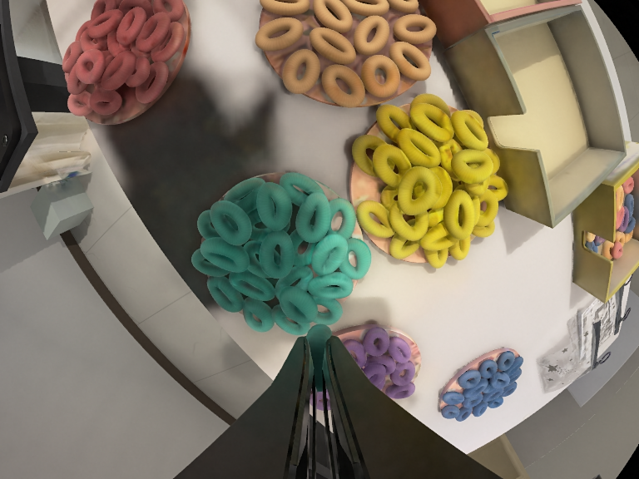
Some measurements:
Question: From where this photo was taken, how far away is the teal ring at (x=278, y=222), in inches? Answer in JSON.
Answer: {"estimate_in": 5.5}

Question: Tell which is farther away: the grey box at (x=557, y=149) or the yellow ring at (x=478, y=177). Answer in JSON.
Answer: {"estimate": "grey box"}

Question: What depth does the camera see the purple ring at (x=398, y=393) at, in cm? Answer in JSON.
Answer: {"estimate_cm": 20.4}

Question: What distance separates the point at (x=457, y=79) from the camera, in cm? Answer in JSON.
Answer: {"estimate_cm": 13.6}

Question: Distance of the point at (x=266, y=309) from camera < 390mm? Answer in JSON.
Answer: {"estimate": true}

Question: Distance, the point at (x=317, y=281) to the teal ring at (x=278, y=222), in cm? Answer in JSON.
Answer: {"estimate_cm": 4.1}

